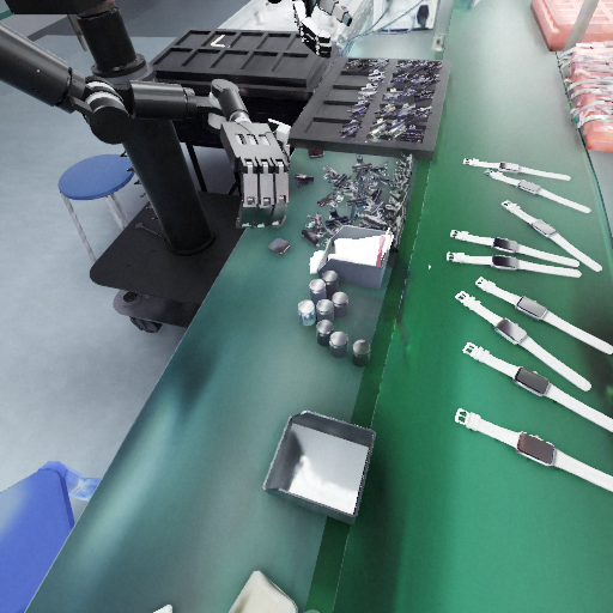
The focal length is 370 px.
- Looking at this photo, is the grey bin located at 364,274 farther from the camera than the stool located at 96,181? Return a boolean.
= false
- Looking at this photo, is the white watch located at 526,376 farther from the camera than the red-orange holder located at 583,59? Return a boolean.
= false
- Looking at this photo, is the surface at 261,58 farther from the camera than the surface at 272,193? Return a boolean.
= true
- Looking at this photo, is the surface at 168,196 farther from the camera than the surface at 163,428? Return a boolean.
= true
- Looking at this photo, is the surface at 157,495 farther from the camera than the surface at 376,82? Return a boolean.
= false
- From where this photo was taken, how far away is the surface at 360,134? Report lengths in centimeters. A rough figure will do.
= 103
